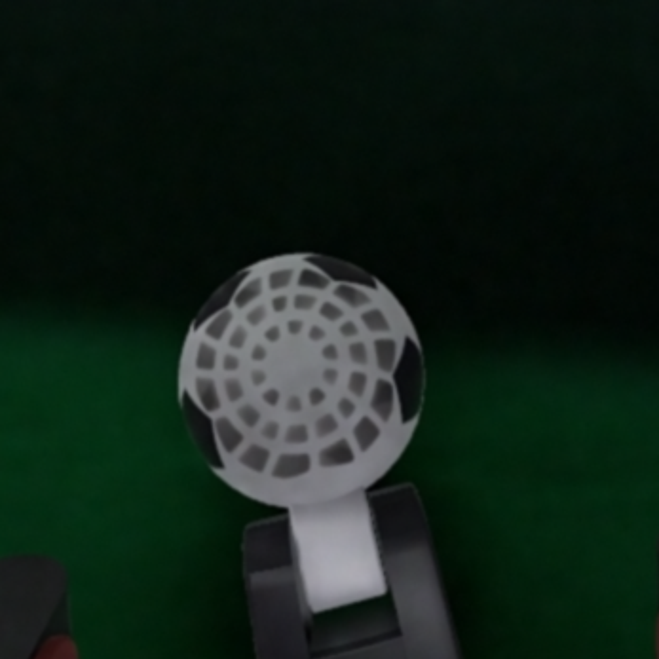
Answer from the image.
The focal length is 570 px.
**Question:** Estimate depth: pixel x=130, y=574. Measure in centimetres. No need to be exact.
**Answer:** 18 centimetres

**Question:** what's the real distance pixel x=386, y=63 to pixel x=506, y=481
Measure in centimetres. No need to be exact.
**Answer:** 16 centimetres

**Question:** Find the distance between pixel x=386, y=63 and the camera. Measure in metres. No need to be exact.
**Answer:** 0.22 metres

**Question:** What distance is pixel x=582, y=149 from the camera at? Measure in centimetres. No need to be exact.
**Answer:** 21 centimetres

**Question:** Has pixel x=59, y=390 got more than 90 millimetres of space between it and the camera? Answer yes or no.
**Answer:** Yes

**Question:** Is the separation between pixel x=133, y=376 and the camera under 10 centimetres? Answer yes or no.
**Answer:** No

